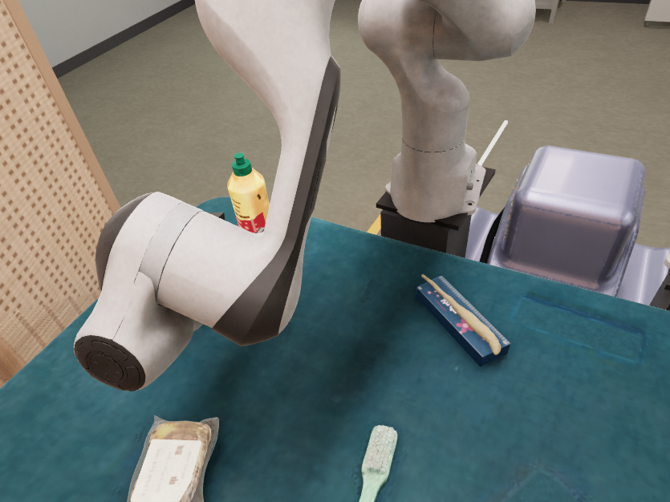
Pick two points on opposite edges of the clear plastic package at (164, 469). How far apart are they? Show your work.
True size ≈ 8.7 cm
Opposite edges: (136, 465), (204, 475)
Apparent size = √((204 − 136)² + (475 − 465)²) = 69 px
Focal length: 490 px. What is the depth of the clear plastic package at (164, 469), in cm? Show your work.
Depth = focal length × true size / apparent size = 490 × 8.7 / 69 = 61.8 cm
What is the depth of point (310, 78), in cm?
37.8
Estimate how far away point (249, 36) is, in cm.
36.4
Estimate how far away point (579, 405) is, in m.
0.639
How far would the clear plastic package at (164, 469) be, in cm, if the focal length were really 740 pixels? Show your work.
Depth = focal length × true size / apparent size = 740 × 8.7 / 69 = 93.3 cm
